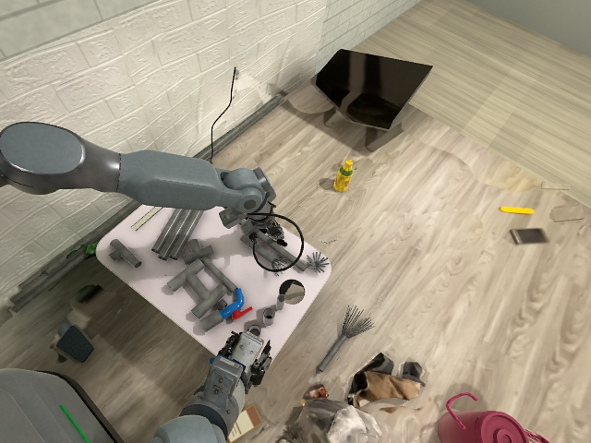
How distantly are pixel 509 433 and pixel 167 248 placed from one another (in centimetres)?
98.7

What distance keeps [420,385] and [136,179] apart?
1.00 meters

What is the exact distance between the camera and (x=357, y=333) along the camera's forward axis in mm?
1047

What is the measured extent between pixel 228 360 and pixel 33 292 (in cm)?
95.7

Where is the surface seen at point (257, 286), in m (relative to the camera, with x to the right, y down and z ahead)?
(-0.108, 0.183, 0.893)

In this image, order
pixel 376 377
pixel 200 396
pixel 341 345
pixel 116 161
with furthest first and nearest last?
1. pixel 341 345
2. pixel 376 377
3. pixel 116 161
4. pixel 200 396

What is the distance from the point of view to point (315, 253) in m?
0.96

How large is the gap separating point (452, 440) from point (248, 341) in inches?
29.31

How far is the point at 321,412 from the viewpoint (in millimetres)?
896

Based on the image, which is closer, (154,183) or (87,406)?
(154,183)

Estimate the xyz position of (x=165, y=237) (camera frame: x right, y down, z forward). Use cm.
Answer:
(-37.5, 4.7, 91.6)

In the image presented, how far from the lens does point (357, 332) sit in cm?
107.0

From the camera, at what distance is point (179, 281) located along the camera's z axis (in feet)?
2.79

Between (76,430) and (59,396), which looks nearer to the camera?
(76,430)

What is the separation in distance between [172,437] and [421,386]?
878 millimetres

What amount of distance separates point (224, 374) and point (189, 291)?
47.6 centimetres

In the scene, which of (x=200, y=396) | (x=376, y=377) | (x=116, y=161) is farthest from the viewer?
(x=376, y=377)

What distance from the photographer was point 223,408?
0.44 m

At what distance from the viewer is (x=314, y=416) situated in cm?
89.1

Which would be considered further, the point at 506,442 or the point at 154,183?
the point at 506,442

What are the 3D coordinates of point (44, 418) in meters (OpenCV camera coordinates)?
(-0.537, 0.423, 0.680)

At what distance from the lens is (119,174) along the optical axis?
1.759 feet

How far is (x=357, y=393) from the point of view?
3.182 feet
